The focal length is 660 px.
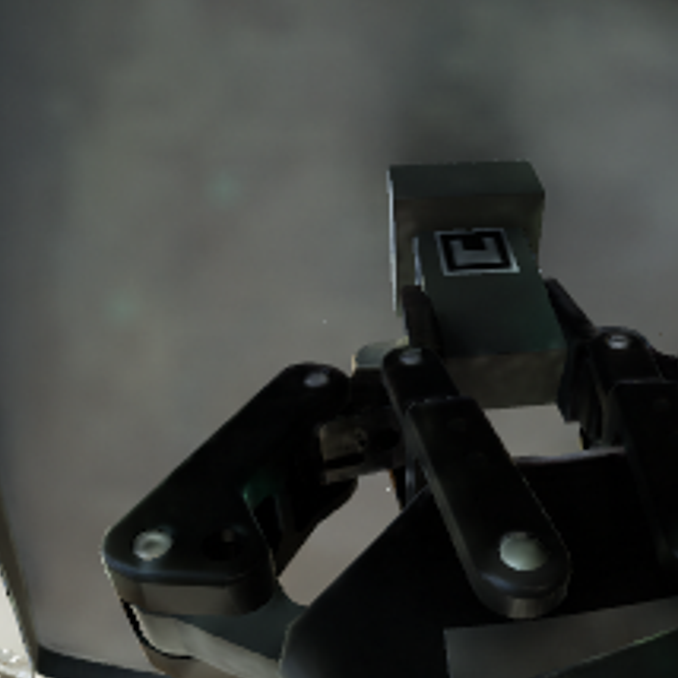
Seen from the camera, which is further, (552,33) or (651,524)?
(552,33)

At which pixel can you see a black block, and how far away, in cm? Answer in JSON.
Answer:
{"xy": [438, 223], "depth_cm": 17.3}

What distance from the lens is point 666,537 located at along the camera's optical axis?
0.239 feet

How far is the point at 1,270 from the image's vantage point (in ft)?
0.744

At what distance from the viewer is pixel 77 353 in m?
0.255

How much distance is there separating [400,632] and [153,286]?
184 mm

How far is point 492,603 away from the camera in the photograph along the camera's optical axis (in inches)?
2.79

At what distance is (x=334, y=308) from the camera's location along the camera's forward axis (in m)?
0.239

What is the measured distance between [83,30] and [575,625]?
0.189m

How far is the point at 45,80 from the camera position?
178mm

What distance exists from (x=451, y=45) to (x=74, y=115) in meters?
0.118

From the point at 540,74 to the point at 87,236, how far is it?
6.28 inches

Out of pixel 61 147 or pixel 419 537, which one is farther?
pixel 61 147

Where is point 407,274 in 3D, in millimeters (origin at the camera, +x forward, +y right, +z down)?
(185, 19, -18)

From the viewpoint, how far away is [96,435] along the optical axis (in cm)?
29.0

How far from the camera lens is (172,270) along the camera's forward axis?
227 millimetres

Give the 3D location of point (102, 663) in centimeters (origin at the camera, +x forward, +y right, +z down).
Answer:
(51.2, -20.9, 29.1)
